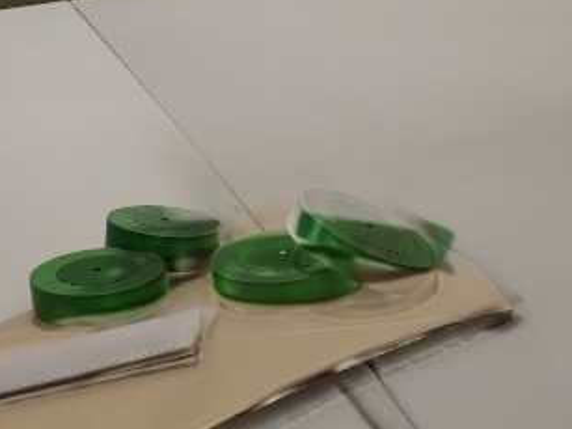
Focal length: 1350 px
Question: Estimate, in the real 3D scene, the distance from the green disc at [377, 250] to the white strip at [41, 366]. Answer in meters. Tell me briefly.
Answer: Estimated: 0.174 metres.

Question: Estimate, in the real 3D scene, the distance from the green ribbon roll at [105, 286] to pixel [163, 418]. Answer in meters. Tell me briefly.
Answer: Estimated: 0.136 metres.

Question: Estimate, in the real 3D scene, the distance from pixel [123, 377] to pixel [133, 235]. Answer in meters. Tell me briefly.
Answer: Estimated: 0.135 metres.

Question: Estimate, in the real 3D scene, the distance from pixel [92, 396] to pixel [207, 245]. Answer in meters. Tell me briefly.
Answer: Estimated: 0.165 metres.

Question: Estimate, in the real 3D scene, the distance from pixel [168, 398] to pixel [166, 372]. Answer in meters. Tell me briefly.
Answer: Estimated: 0.029 metres.

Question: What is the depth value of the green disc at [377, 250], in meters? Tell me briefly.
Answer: Roughly 0.672 metres from the viewpoint.

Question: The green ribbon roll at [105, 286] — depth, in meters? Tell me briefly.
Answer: Estimated at 0.689 metres.

